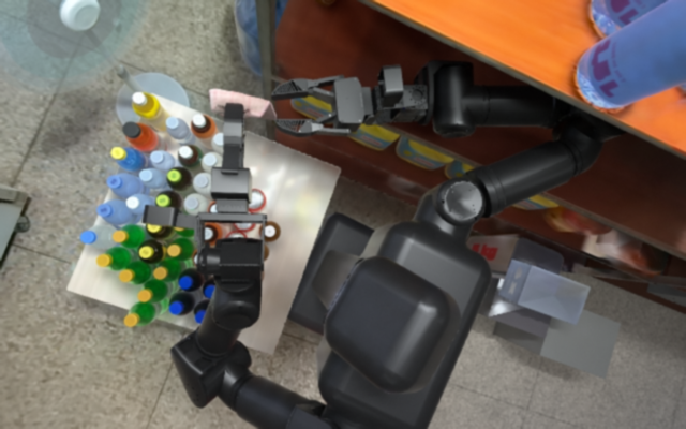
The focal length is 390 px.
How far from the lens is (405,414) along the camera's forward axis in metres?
0.611

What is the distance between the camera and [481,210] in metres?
0.659

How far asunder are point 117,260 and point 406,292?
80.7cm

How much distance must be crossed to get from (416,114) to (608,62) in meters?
0.290

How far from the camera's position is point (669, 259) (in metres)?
1.473

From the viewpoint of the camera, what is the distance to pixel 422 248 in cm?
63.4

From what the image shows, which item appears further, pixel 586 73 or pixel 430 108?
pixel 430 108

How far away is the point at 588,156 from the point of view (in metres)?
0.703

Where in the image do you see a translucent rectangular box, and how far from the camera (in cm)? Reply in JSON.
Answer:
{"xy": [547, 295], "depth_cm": 141.6}

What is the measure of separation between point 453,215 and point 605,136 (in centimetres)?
30.5

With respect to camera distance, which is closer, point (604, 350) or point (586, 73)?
point (586, 73)

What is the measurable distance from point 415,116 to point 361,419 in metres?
0.520

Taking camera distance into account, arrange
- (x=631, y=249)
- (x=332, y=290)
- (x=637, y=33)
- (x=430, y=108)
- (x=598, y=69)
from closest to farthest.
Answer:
(x=637, y=33) → (x=598, y=69) → (x=430, y=108) → (x=332, y=290) → (x=631, y=249)

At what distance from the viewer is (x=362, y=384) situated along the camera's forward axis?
60.8 centimetres

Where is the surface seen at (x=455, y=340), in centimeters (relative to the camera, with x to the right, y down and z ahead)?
(17.9, 20.1, 62.9)

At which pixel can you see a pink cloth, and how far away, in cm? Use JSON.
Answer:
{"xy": [219, 100], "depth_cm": 61.8}

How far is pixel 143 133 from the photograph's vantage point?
3.346ft

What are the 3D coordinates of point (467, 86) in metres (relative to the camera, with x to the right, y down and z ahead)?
(0.221, -0.227, 0.699)

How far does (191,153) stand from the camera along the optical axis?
3.317 ft
